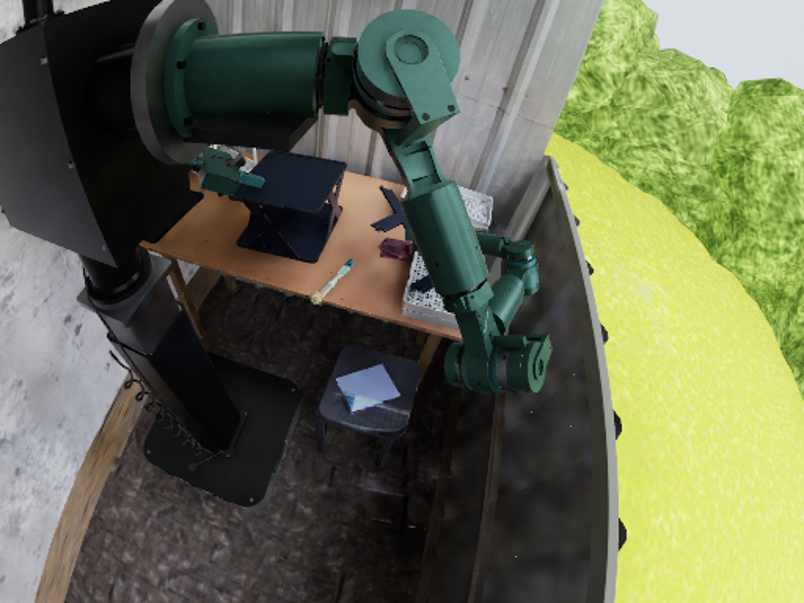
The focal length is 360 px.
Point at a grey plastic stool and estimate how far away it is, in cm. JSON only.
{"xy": [368, 423], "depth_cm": 108.5}
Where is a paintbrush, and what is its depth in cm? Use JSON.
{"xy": [319, 294], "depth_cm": 86.3}
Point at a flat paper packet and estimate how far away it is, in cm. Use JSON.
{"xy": [354, 390], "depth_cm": 113.8}
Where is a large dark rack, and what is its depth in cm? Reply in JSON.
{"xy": [283, 215], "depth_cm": 83.2}
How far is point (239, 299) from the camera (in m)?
1.841
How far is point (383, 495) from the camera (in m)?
1.341
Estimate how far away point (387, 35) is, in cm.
20.4
